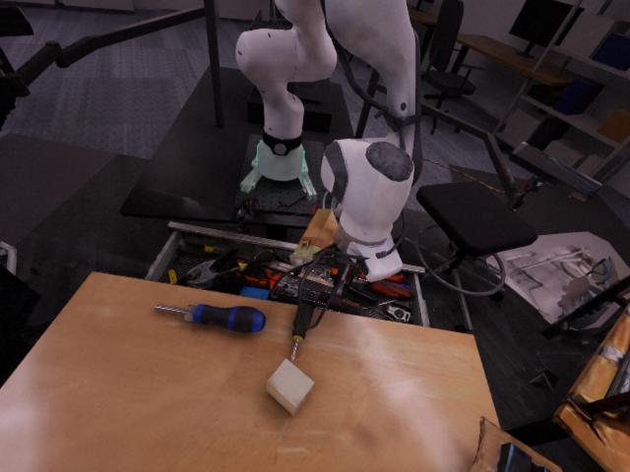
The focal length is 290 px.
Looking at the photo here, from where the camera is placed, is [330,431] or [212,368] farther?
[212,368]

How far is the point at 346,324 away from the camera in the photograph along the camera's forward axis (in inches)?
20.48

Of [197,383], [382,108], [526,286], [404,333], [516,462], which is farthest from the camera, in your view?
[526,286]

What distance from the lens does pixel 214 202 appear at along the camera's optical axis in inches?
34.92

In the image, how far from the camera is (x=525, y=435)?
0.794 meters

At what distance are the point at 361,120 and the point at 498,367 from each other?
1372 millimetres

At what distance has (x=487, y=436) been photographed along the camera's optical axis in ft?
1.244

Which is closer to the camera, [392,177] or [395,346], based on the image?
[392,177]

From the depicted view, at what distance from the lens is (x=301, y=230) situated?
6.192 feet

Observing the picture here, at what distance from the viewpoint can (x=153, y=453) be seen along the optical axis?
0.361 m

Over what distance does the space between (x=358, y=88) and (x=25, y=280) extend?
1785 millimetres

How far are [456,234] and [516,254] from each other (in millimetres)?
1053

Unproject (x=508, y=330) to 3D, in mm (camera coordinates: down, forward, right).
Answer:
(527, 1599, 1073)

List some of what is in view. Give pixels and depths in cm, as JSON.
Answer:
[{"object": "silver spring clamp", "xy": [206, 272], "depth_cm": 64.1}, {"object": "cream block", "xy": [286, 391], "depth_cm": 39.1}, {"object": "high stool", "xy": [466, 202], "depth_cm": 146.4}]

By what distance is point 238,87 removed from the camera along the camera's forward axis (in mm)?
1485

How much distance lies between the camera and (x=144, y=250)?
1.605 m

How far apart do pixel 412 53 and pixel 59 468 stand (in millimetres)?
710

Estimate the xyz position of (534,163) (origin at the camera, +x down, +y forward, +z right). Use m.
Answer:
(-0.153, 0.610, 0.464)
